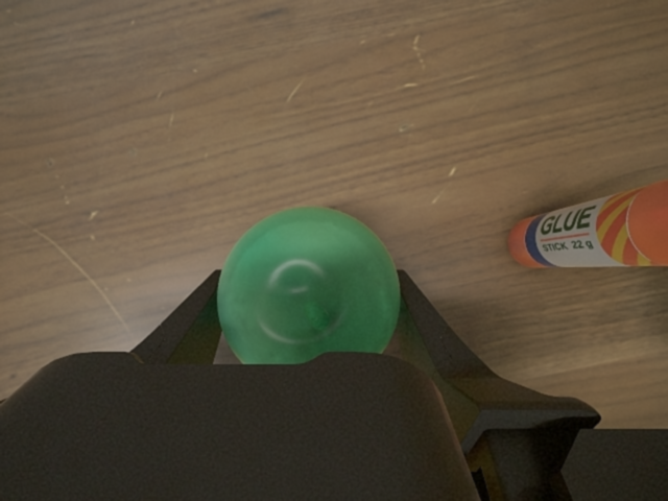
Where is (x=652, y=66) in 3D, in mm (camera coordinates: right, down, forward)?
(176, -102, 197)

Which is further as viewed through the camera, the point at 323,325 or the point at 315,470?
the point at 323,325

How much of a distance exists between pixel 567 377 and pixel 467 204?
10.5cm

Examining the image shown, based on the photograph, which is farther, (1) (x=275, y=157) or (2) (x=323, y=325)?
(1) (x=275, y=157)

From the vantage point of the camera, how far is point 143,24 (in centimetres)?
19.9

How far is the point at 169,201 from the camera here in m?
0.193

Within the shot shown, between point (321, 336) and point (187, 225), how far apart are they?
0.115 m

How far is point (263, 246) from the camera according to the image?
123 mm

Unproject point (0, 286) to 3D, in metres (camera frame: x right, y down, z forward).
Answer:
(-0.179, 0.019, 0.191)

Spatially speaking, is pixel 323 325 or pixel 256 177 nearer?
pixel 323 325

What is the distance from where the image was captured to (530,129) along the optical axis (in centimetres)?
19.5

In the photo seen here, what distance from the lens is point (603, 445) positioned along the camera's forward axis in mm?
72

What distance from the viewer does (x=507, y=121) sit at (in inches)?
7.70

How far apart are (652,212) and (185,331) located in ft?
0.479

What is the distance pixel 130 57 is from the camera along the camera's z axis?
0.649 ft

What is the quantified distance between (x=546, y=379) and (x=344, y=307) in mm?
139

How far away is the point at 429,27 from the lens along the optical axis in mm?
199
